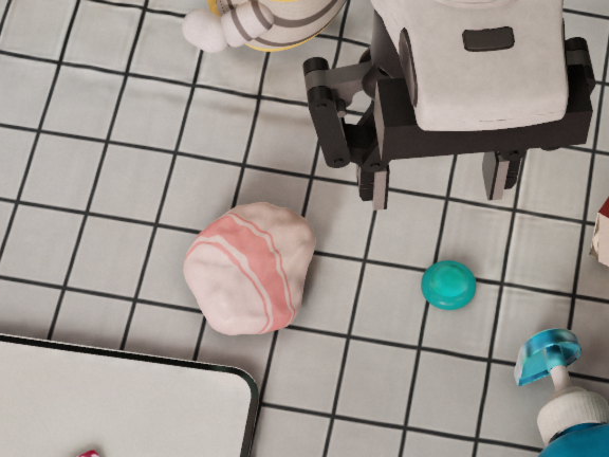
Work out how far the spot at column 217, row 305 is from the camera's viewpoint. Report lengths in m.
Around 1.26 metres
Determine the distance from the small teal disc at column 459, row 288 to the spot at column 215, row 276. Report lengths in m.
Around 0.13 metres
distance the spot at column 217, row 305 and the spot at column 284, row 288
Report lengths in m.
Around 0.04 metres
What distance is there between the spot at column 246, row 376 and the spot at column 41, row 343 (m)?
Around 0.11 metres
Estimate the distance from the camera to the small teal disc at column 459, row 288. Report lengths in m.
Around 1.28 metres
What's the distance from my viewpoint to the spot at column 284, row 288 (m)?
Around 1.27 metres
which is deeper the spot at column 527, row 28 or the spot at column 41, row 343
The spot at column 41, row 343
